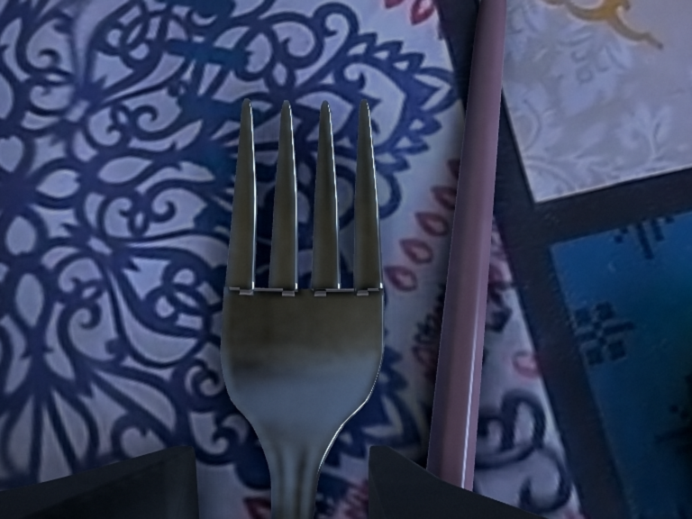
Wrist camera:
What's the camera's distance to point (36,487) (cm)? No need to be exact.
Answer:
8 cm or so.
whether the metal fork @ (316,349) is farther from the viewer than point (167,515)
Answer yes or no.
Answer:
Yes
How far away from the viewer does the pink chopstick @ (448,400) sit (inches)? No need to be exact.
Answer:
It's 5 in away.
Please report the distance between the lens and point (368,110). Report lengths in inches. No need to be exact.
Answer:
Around 5 in.
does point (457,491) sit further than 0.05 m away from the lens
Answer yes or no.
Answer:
Yes
